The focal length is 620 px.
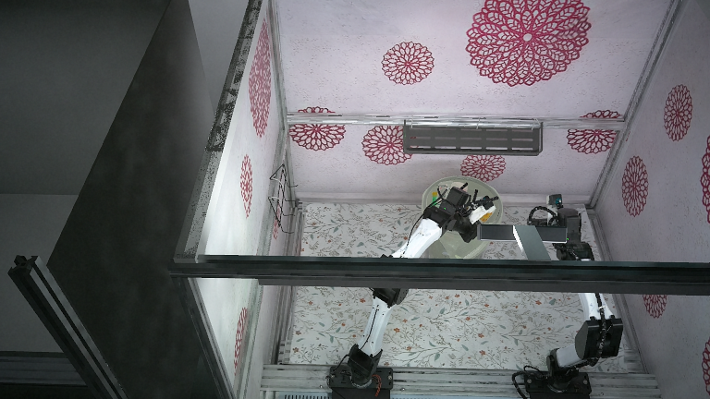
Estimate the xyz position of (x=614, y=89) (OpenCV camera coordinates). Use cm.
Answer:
(87.0, -37.1, 206.5)

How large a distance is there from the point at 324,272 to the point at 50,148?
1728 millimetres

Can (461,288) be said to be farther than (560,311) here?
No

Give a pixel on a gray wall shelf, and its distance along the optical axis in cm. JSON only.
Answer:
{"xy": [483, 142], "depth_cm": 216.4}

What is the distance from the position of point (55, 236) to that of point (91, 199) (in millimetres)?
1257

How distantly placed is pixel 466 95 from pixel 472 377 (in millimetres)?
932

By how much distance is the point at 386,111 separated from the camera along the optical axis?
2165 mm

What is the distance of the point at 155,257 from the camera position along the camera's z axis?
1.632 metres

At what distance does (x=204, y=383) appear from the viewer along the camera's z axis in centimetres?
274.3

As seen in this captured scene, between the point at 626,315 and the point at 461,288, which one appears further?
the point at 626,315

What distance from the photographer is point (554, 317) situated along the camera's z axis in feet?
6.851

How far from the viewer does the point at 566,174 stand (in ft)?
7.776

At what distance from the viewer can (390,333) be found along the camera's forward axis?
2.048 meters

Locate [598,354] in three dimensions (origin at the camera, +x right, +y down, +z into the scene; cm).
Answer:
(60.4, 38.4, 152.6)

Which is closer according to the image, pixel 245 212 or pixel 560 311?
pixel 245 212

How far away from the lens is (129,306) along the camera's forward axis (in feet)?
4.797

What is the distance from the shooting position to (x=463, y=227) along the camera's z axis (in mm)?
1892

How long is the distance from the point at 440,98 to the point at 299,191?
705mm
